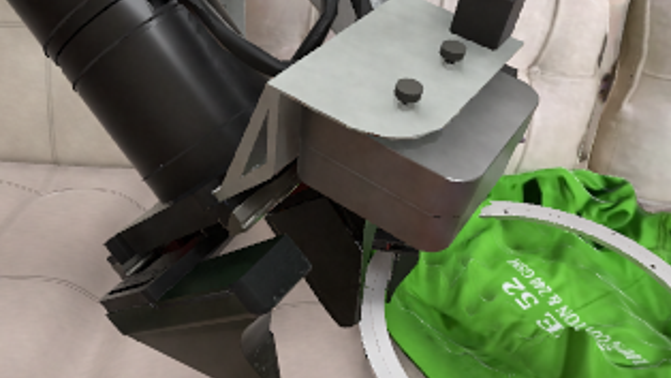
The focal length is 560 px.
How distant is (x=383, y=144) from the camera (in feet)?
0.36

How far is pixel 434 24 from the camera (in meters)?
0.14

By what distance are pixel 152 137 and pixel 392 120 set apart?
9.1 centimetres

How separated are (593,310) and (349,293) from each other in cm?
55.5

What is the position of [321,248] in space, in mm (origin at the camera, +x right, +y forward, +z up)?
(-7, 249, -27)

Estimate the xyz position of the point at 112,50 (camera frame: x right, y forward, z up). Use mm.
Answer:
(-66, 164, 40)

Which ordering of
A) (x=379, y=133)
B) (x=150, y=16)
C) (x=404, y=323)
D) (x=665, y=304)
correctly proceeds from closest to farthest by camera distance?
(x=379, y=133) → (x=150, y=16) → (x=404, y=323) → (x=665, y=304)

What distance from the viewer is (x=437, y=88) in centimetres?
12.0

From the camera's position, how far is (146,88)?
0.548ft

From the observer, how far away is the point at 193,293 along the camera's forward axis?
152 millimetres

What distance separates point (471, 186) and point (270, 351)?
0.12 metres

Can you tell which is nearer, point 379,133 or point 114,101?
point 379,133

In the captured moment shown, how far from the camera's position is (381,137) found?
11.3cm

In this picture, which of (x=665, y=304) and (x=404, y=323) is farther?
(x=665, y=304)

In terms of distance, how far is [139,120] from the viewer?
0.17m

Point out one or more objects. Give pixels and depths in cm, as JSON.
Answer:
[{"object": "circular frame ring", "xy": [377, 351], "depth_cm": 56.5}]

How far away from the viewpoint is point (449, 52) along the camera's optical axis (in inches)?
4.90

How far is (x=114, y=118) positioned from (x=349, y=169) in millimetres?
91
